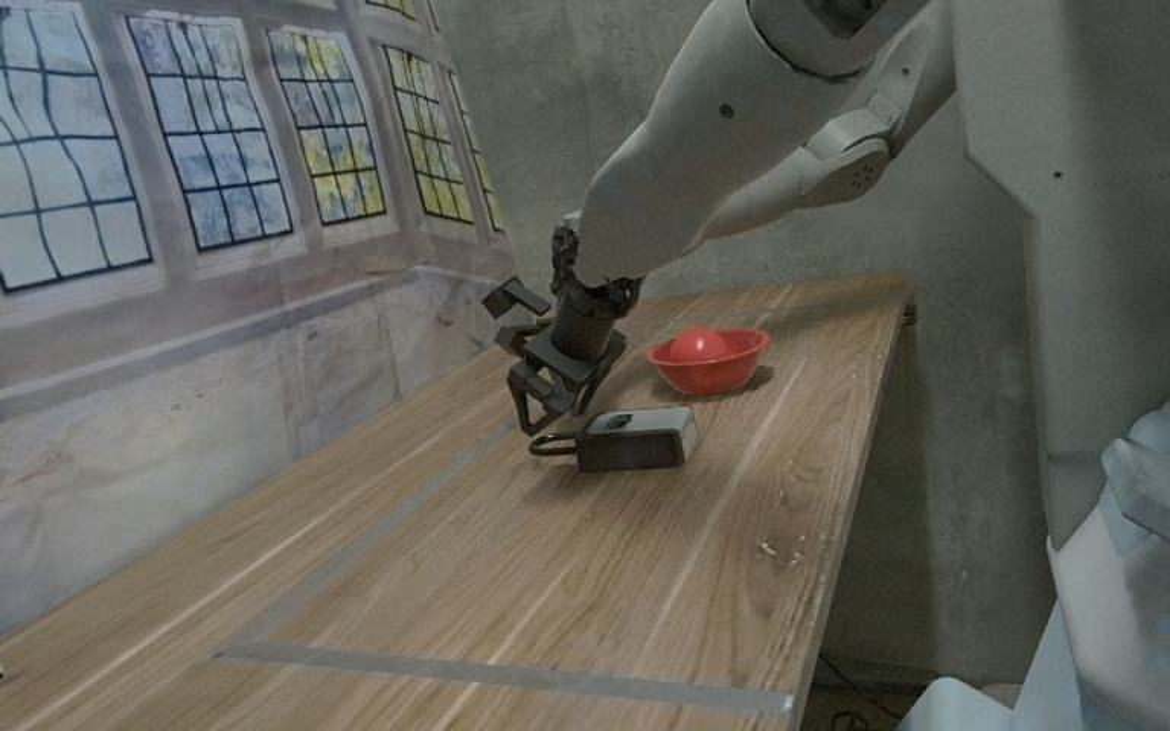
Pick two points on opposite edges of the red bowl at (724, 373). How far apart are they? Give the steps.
Real size: about 13.0 cm
Opposite edges: (661, 374), (761, 352)
Size in the image = sqrt((761 - 661)^2 + (374 - 352)^2) = 102 px
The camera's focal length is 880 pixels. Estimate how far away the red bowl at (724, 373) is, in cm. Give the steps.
Distance from the camera = focal length * real size / size in the image = 880 * 13.0 / 102 = 112.2 cm
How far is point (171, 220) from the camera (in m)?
1.011
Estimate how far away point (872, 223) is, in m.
1.637
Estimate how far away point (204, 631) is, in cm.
76.5
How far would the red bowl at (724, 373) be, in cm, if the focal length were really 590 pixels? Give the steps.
Distance from the camera = focal length * real size / size in the image = 590 * 13.0 / 102 = 75.2 cm
